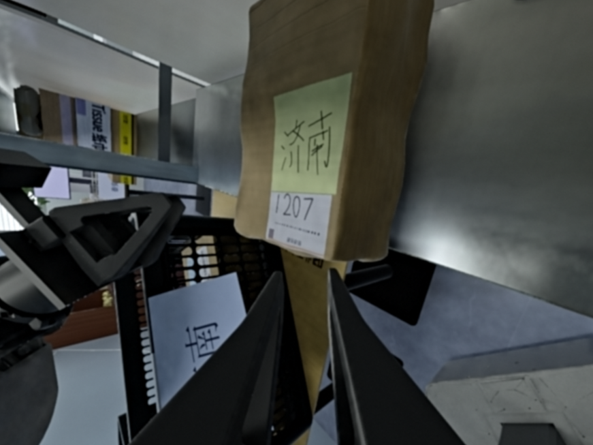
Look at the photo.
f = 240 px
Which way is the brown parcel at (313, 195) from the fingertips, left or right, and how far?
0.4 cm right.

Need to know: does aligning with pixel (263, 69) require a leftward move of the jaws?
Yes.

What left-right shift would put the TCP in line with pixel (78, 244)?
18.1 cm left.

how far is pixel (3, 320) off the gripper centerline, left or right?
27.7 cm left.

What is the remaining forward travel for the fingers to reach the brown parcel at (313, 195)?
8.8 cm.

How far ahead of the fingertips is pixel (78, 244), measured along the gripper's pointing direction?
7.0 cm.

